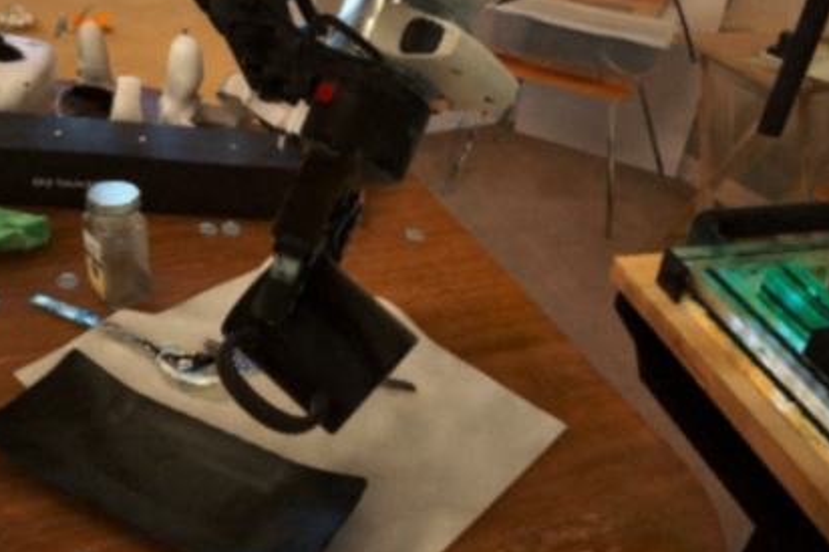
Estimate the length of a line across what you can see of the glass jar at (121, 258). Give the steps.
True size: about 5.1 cm
Opposite edges: (88, 261), (148, 256)
Apparent size = sqrt((148 - 88)^2 + (261 - 256)^2) = 60 px
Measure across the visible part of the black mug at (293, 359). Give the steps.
True size: about 10.6 cm
Opposite edges: (246, 412), (360, 285)
Apparent size = sqrt((360 - 246)^2 + (412 - 285)^2) = 171 px
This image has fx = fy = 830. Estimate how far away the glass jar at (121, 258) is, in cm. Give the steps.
Distance from the camera = focal length * true size / apparent size = 830 * 5.1 / 60 = 70.5 cm
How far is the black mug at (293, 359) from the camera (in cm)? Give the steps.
Distance from the camera = focal length * true size / apparent size = 830 * 10.6 / 171 = 51.5 cm
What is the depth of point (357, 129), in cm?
50.2
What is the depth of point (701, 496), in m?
0.64
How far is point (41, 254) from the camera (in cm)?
80.0
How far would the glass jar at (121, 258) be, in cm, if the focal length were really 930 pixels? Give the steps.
Distance from the camera = focal length * true size / apparent size = 930 * 5.1 / 60 = 79.0 cm
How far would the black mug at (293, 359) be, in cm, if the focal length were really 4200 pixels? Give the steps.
Distance from the camera = focal length * true size / apparent size = 4200 * 10.6 / 171 = 260.4 cm
